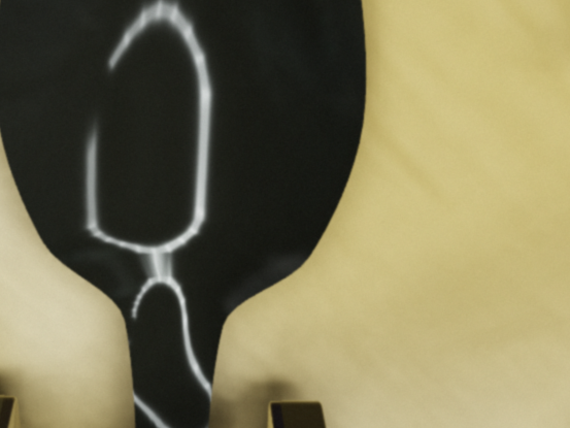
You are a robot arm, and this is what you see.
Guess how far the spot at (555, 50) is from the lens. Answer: 11.4cm
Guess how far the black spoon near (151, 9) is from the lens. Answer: 10.5cm
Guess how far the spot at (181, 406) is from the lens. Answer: 12.5cm
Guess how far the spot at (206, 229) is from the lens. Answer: 11.8cm
